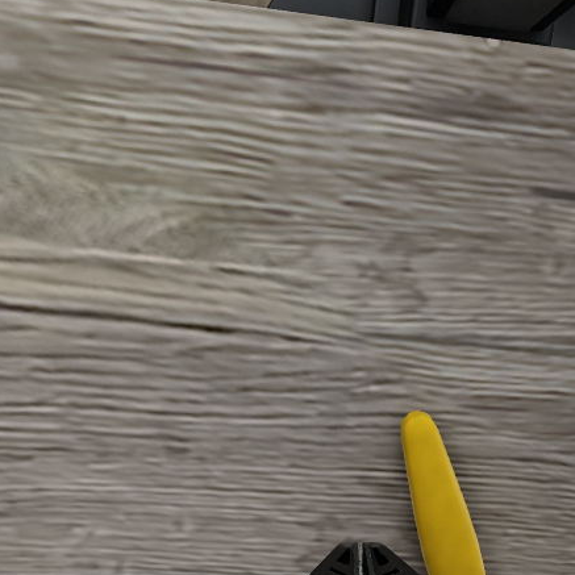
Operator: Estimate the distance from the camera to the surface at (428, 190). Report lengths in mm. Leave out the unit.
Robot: 110
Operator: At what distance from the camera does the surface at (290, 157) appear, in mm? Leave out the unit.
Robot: 105
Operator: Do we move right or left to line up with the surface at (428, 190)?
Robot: right
